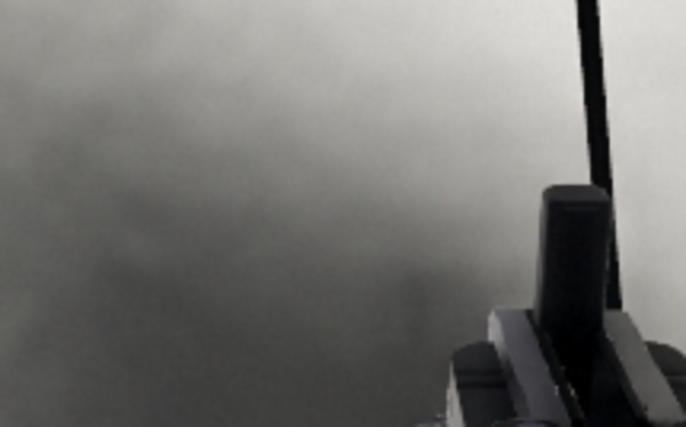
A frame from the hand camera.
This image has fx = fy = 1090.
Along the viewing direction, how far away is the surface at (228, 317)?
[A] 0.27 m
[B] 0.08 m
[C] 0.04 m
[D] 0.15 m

[A]

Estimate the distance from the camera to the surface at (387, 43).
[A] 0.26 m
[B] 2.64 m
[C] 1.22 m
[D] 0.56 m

[A]

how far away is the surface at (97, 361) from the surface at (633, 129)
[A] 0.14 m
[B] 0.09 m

[A]

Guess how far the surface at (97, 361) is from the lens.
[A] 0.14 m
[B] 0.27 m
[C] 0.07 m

[B]

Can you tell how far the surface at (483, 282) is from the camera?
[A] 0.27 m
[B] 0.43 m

[A]

